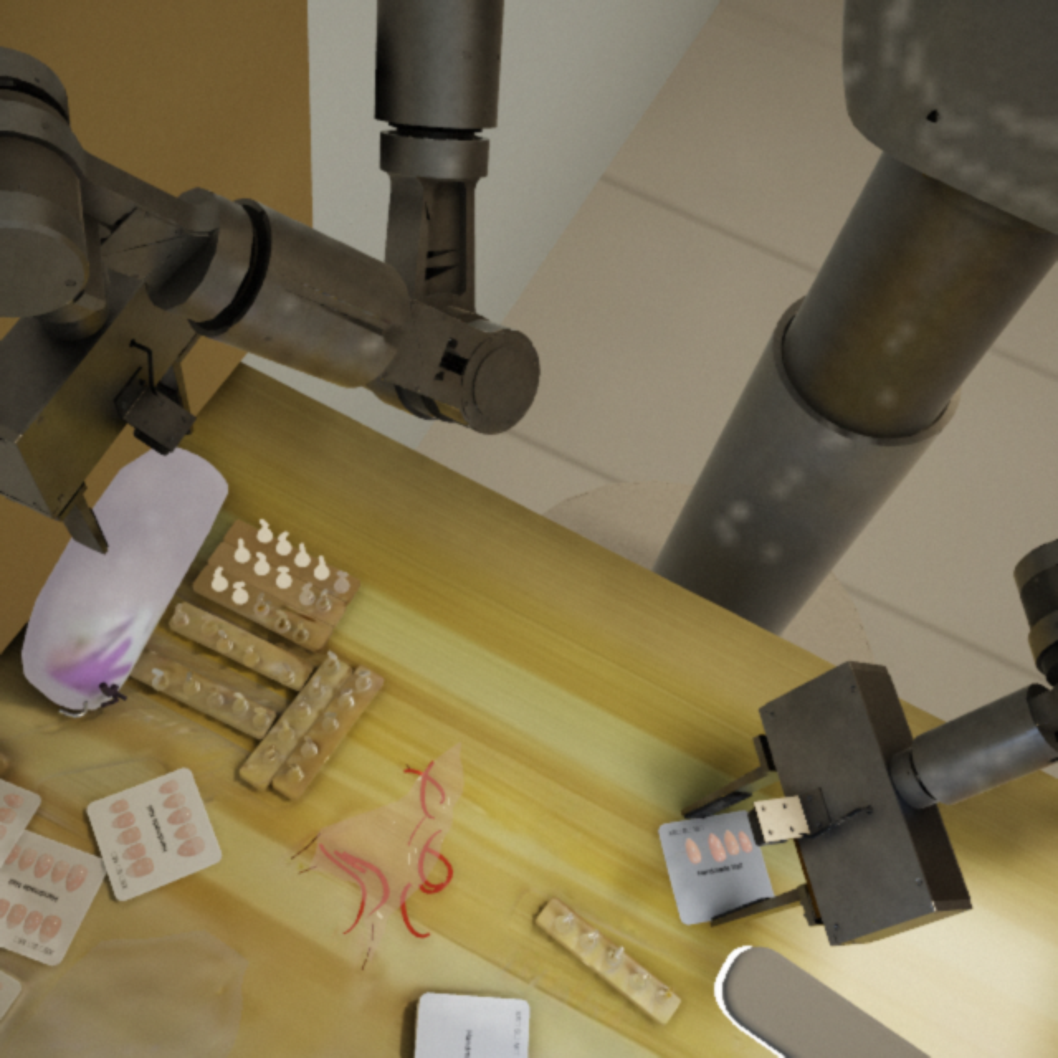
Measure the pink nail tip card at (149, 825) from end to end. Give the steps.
Physical size ≈ 7.4 cm
Edge pixels: (135, 787), (171, 882)
Size in the image = √((171 − 135)² + (882 − 787)²) = 102 px
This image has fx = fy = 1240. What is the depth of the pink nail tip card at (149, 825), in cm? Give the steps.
Depth = focal length × physical size / size in the image = 1240 × 7.4 / 102 = 90.0 cm
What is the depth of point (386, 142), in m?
0.73
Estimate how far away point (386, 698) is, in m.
0.94
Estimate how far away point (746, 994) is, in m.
0.56
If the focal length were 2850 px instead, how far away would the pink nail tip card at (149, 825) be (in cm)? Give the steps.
Depth = focal length × physical size / size in the image = 2850 × 7.4 / 102 = 206.8 cm
